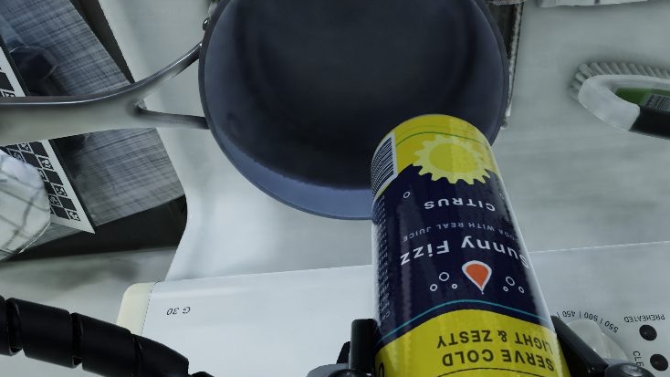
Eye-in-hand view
* **dist pixel (432, 105) to pixel (2, 210) (mm):** 535
* **pixel (513, 36) distance from lens (mm):** 344
* **pixel (157, 210) → pixel (513, 36) length (mm):** 541
* **camera range to pixel (2, 210) (mm):** 595
* **depth at pixel (157, 210) (mm):** 696
